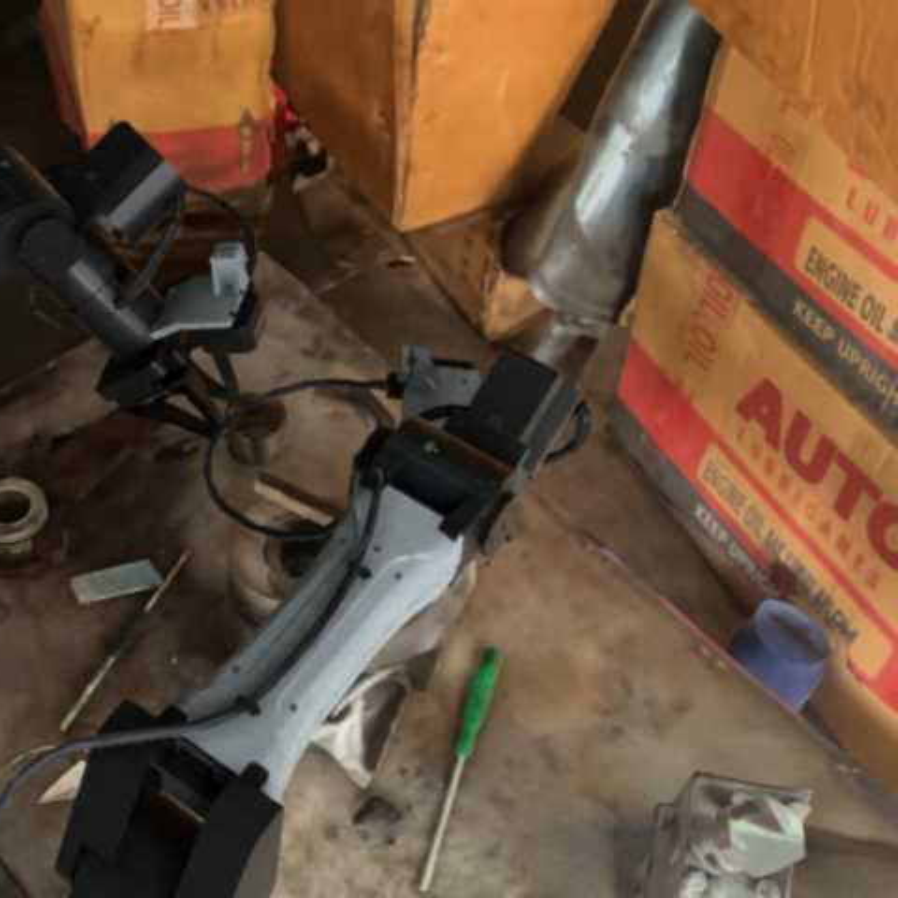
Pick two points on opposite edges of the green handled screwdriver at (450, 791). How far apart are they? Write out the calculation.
Physical size ≈ 22.1 cm
Edge pixels: (421, 890), (493, 647)
Apparent size = √((493 - 421)² + (890 - 647)²) = 253 px
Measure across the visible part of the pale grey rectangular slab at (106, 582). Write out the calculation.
Physical size ≈ 7.6 cm
Edge pixels: (73, 590), (156, 572)
Apparent size = √((156 - 73)² + (590 - 572)²) = 85 px
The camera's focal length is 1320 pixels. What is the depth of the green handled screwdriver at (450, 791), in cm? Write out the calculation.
Depth = focal length · physical size / apparent size = 1320 · 22.1 / 253 = 115.3 cm
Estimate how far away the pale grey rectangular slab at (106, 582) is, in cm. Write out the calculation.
Depth = focal length · physical size / apparent size = 1320 · 7.6 / 85 = 118.0 cm
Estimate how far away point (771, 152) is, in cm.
139.1
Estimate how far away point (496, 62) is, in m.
1.592
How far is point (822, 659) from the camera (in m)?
1.486
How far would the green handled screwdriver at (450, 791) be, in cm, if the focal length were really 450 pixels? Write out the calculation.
Depth = focal length · physical size / apparent size = 450 · 22.1 / 253 = 39.3 cm
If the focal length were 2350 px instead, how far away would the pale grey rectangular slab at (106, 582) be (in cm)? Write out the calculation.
Depth = focal length · physical size / apparent size = 2350 · 7.6 / 85 = 210.1 cm
